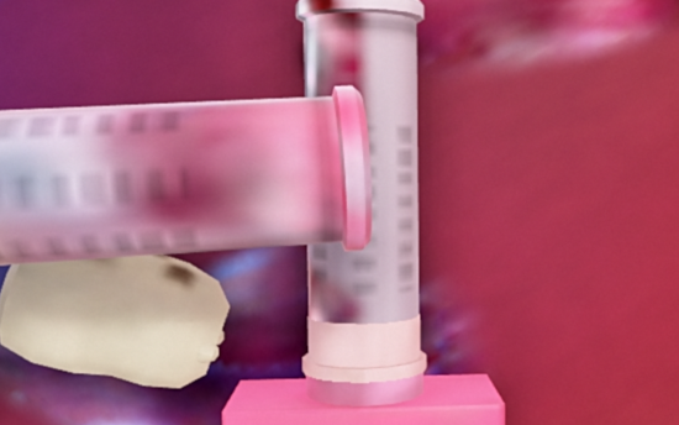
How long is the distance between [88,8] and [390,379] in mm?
92

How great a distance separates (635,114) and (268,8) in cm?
7.6

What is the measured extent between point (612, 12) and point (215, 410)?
0.371 feet

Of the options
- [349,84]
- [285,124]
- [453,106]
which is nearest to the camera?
[285,124]

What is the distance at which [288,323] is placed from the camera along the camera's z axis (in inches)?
7.54

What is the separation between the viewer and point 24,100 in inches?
7.52

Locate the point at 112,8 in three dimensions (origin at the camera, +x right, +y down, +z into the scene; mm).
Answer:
(-43, -39, 190)

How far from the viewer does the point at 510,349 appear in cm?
19.1

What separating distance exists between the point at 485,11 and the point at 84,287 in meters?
0.092

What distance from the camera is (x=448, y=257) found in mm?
190

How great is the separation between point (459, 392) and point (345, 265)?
1.32 inches

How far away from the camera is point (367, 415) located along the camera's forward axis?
0.542 ft

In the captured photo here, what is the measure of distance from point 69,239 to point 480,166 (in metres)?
0.090

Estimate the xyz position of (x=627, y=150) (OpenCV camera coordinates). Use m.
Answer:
(0.059, -0.013, 0.188)

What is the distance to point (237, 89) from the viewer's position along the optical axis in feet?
0.623

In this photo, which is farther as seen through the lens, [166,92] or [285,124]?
[166,92]

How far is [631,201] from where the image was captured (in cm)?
18.9

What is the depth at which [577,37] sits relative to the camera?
0.188m

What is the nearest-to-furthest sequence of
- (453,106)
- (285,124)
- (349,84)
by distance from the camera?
(285,124) → (349,84) → (453,106)

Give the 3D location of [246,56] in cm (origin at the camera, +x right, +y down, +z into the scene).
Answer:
(-1.8, -3.1, 19.0)

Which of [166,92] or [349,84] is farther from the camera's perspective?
[166,92]

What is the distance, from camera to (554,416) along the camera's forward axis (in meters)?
0.191
